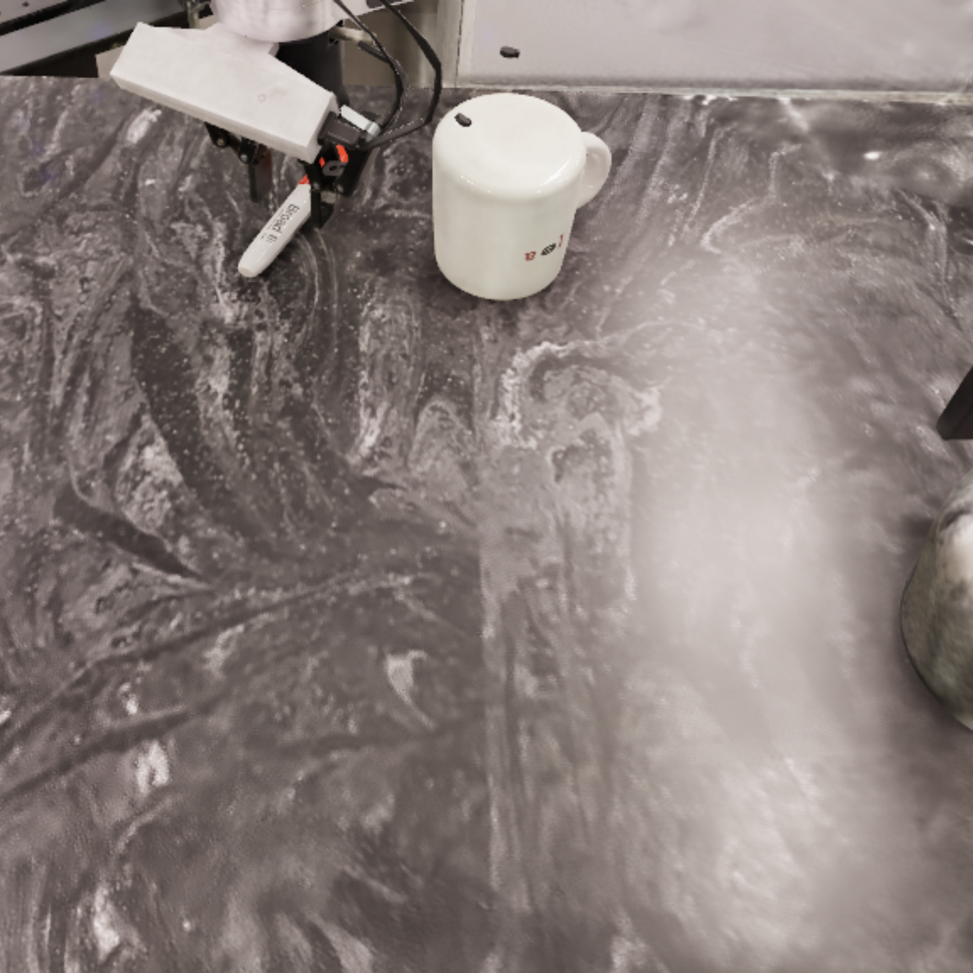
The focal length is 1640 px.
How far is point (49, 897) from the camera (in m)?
0.851
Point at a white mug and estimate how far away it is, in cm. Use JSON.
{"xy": [492, 164], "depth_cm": 104.5}
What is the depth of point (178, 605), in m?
0.962
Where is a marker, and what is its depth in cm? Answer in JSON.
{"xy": [284, 233], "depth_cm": 113.2}
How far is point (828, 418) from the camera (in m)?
1.065
